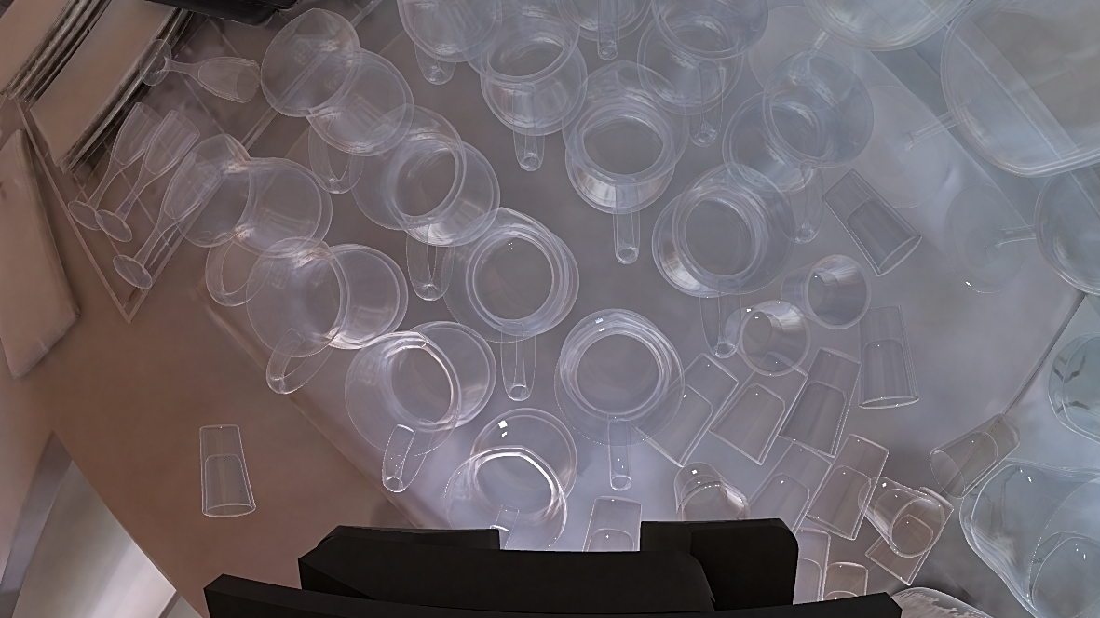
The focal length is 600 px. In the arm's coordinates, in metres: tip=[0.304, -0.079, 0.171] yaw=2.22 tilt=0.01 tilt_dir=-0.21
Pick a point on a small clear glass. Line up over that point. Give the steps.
Small clear glass: at (884, 364)
Where the gripper would land: (581, 440)
Offset right in the picture ≈ 0.152 m
Offset up in the picture ≈ 0.042 m
Picture right, in the arm's axes = (cos(yaw), sin(yaw)) = (cos(2.22), sin(2.22)) = (-0.605, 0.797)
Picture up, in the arm's axes = (-sin(yaw), cos(yaw)) = (-0.797, -0.605)
Move = offset right × picture right + offset up × picture up = 0.152 × (-0.605, 0.797) + 0.042 × (-0.797, -0.605) = (-0.125, 0.096) m
New position = tip + move = (0.304, -0.079) + (-0.125, 0.096) = (0.179, 0.017) m
Distance to move = √((-0.125)² + 0.096²) = 0.158 m
Lined up already (within 0.02 m)? 0.158 ≥ 0.02, so no
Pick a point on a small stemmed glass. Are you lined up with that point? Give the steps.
Small stemmed glass: at (166, 220)
Where the gripper would land: (581, 440)
Offset right in the picture ≈ -0.245 m
Offset up in the picture ≈ 0.121 m
Picture right, in the arm's axes = (cos(yaw), sin(yaw)) = (cos(2.22), sin(2.22)) = (-0.605, 0.797)
Picture up, in the arm's axes = (-sin(yaw), cos(yaw)) = (-0.797, -0.605)
Move = offset right × picture right + offset up × picture up = -0.245 × (-0.605, 0.797) + 0.121 × (-0.797, -0.605) = (0.052, -0.268) m
New position = tip + move = (0.304, -0.079) + (0.052, -0.268) = (0.356, -0.347) m
Distance to move = √(0.052² + (-0.268)²) = 0.273 m
Lined up (within 0.02 m)? 0.273 ≥ 0.02, so no
